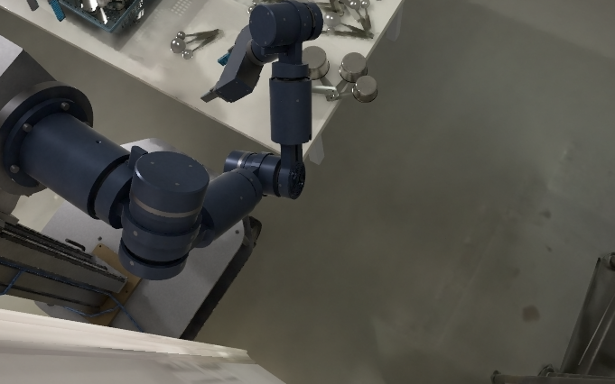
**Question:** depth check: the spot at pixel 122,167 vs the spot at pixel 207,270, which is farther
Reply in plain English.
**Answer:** Between the spot at pixel 122,167 and the spot at pixel 207,270, the object deeper in the scene is the spot at pixel 207,270.

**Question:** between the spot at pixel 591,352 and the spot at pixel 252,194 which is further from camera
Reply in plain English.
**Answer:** For the spot at pixel 591,352 versus the spot at pixel 252,194, the deeper object is the spot at pixel 591,352.

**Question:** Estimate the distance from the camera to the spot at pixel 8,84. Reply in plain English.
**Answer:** The distance from the camera to the spot at pixel 8,84 is 716mm.

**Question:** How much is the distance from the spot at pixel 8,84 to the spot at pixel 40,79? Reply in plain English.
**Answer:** The segment joining the spot at pixel 8,84 and the spot at pixel 40,79 has a length of 50mm.

